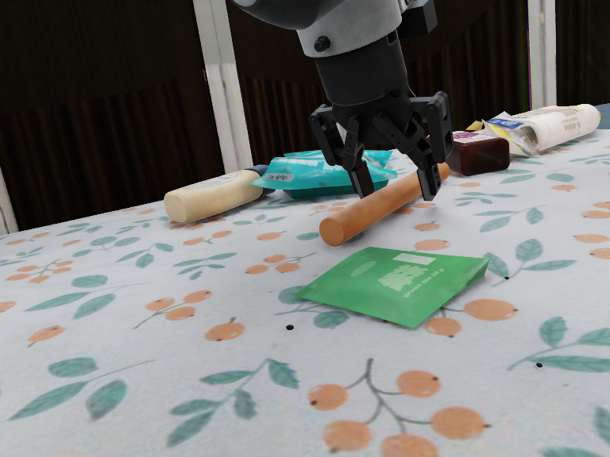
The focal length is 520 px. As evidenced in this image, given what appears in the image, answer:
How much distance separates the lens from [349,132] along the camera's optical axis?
49.9cm

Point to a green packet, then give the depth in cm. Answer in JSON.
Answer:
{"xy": [360, 278], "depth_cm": 34.5}

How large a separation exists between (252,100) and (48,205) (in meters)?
0.470

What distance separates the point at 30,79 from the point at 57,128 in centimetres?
9.9

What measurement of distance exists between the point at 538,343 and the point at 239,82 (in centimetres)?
92.9

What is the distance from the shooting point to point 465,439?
201 millimetres

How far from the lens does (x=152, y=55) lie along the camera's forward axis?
1.006m

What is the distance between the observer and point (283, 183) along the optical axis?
0.624 m

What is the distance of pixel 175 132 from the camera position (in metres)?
1.050

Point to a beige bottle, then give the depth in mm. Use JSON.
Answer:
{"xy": [218, 190], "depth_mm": 609}

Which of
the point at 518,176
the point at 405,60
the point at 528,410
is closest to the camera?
the point at 528,410

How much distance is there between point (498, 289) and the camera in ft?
1.063

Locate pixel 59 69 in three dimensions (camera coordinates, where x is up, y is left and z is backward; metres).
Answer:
(0.301, 0.463, -0.984)

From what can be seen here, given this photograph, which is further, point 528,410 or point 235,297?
point 235,297

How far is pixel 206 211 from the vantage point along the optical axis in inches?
23.69

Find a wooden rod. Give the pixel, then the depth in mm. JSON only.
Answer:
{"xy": [358, 213], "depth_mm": 463}

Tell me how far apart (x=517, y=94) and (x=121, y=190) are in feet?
3.021

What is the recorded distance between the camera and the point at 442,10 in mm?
1272

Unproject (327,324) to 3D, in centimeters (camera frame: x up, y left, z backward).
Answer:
(-5.7, -1.4, -31.3)

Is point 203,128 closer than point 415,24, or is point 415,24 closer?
point 415,24
